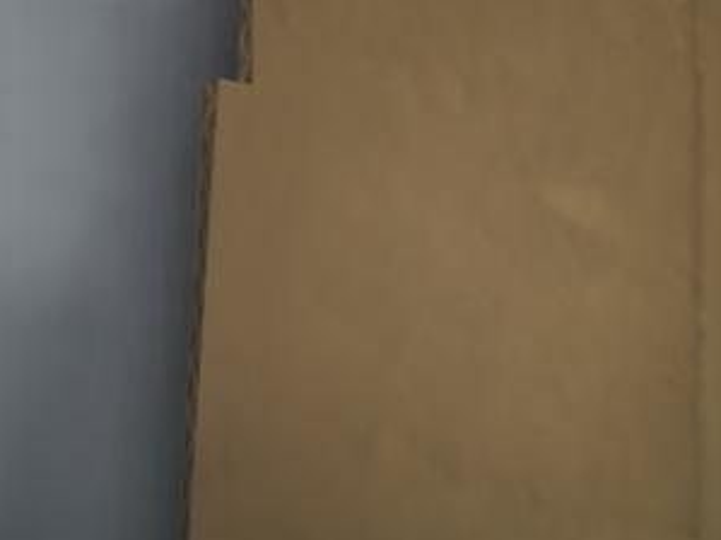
Question: How far would I have to move to get from the surface at (232, 222) to the surface at (314, 338) in a straight line (inches)? Leave out the unit.
Answer: 0.4

Question: what depth is the surface at (555, 447) at
Give it in inches. Leave out the unit.
Answer: 5.0

Question: So how far away from us is the surface at (500, 529) in this picture (inches)? Leave out the unit.
Answer: 4.8

Question: Check whether the distance from the camera to the surface at (314, 338) is below 10 inches. Answer yes or no.
Answer: yes

Question: Is the surface at (232, 222) less than 9 inches from the camera? Answer yes or no.
Answer: yes

Question: How far does the surface at (20, 439) lie from the point of view of this shot (inches)? Leave out the unit.
Answer: 4.9

Question: What's the depth to the surface at (362, 317) (inches)? Leave out the unit.
Answer: 4.6

Question: Could you estimate how far the surface at (114, 336) is from the camera (inches)? Leave out the unit.
Answer: 5.0

